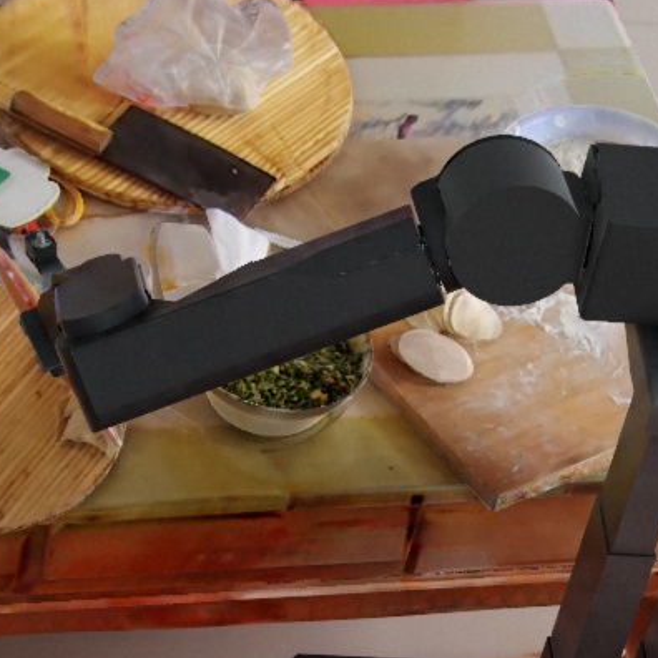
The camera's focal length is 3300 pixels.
The real-world distance between the white hand fan seen at (20, 200) and the dark cleaver seen at (170, 165) is approximately 18 centimetres.
The z-distance from the camera to the spot at (565, 153) is 379 centimetres.
The picture puts the dark cleaver seen at (170, 165) at a depth of 373 centimetres.
In this photo, of the spot at (637, 303) and the dough wrapper seen at (474, 328), the one closer to the camera is the spot at (637, 303).
The distance between the camera and the white hand fan seen at (20, 200) comes out to 367 centimetres.
